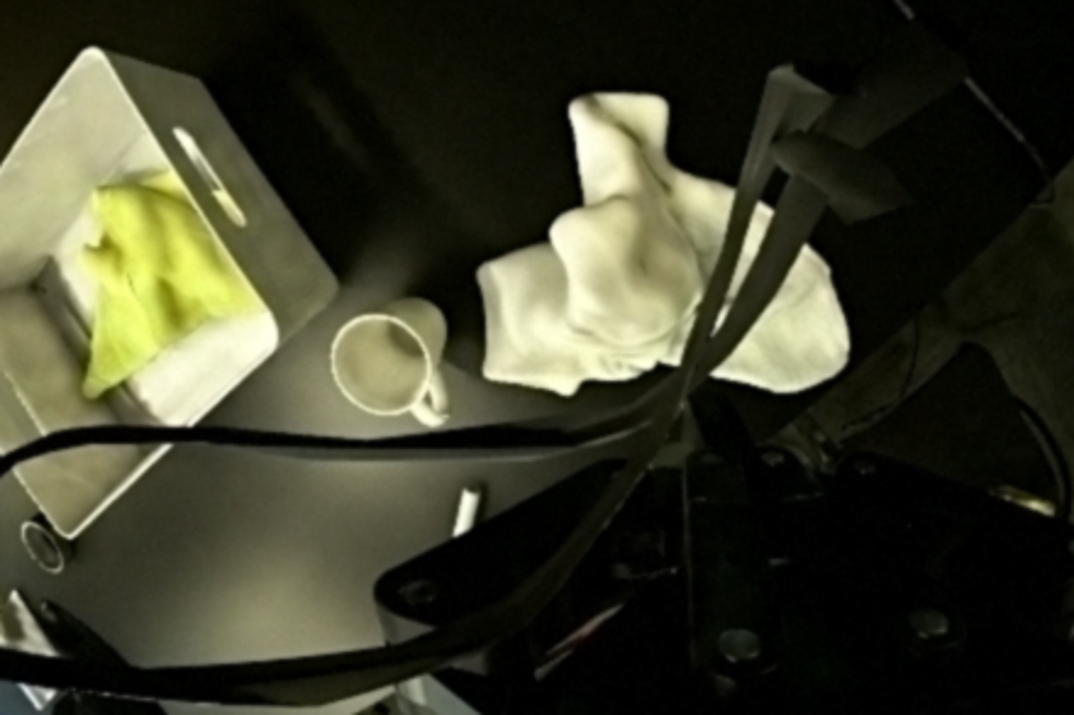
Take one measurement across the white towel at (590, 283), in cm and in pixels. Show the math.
Physical size ≈ 27.1 cm
Endpoints: (551, 390), (659, 98)
Size in pixels = √((659 - 551)² + (390 - 98)²) = 311 px
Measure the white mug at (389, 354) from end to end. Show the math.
Physical size ≈ 8.6 cm
Endpoints: (386, 305), (393, 414)
Size in pixels = √((393 - 386)² + (414 - 305)²) = 109 px
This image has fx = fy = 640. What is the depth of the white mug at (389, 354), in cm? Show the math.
Depth = focal length · physical size / size in pixels = 640 · 8.6 / 109 = 50.5 cm
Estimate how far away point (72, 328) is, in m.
0.588
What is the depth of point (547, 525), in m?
0.101
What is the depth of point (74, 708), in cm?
73.7
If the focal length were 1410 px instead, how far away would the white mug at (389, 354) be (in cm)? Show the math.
Depth = focal length · physical size / size in pixels = 1410 · 8.6 / 109 = 111.2 cm
